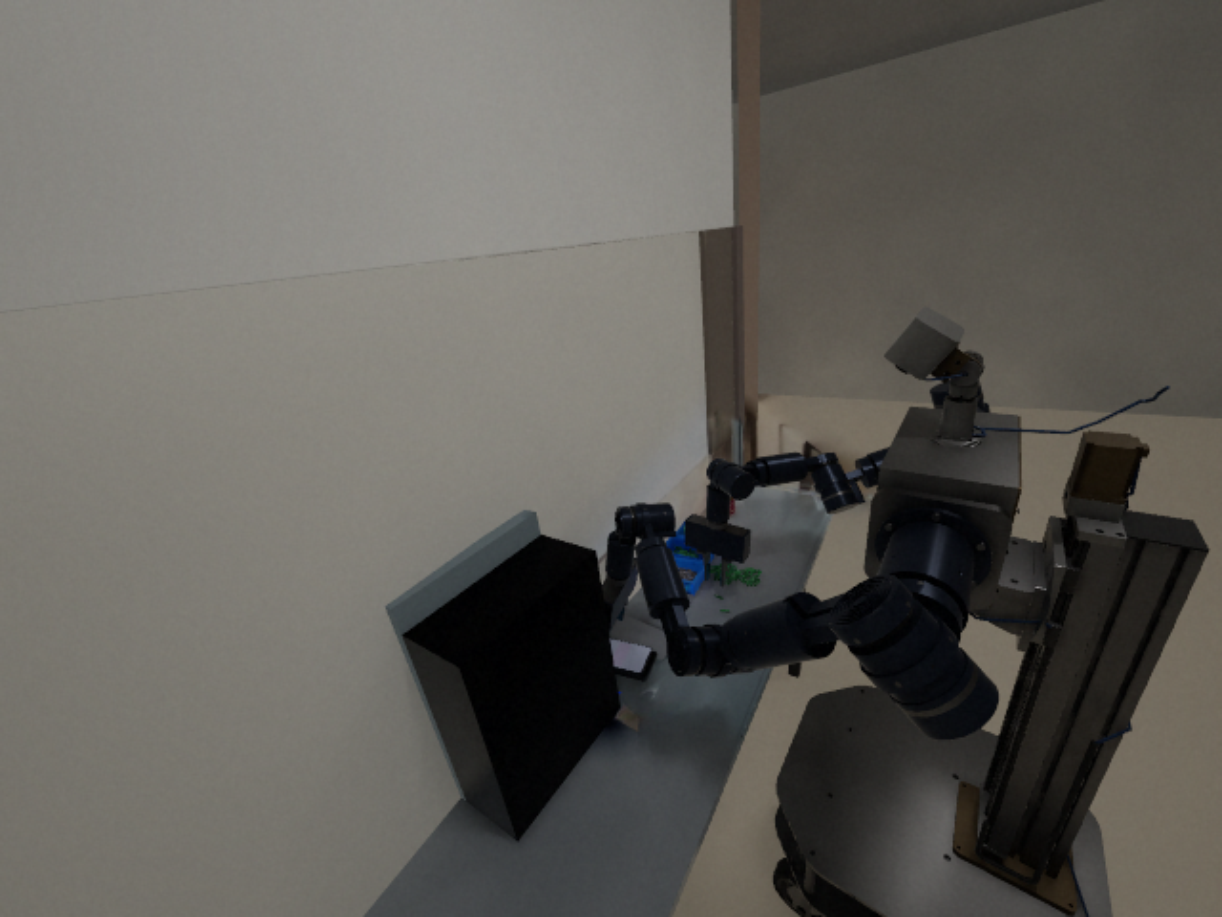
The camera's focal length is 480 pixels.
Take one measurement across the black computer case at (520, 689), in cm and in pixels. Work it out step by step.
Actual size: about 33.6 cm
Edge pixels: (435, 723), (612, 655)
Size in pixels = sqrt((612 - 435)^2 + (723 - 655)^2) = 190 px
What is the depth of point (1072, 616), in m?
0.71
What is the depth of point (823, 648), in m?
0.60
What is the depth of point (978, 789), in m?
1.09
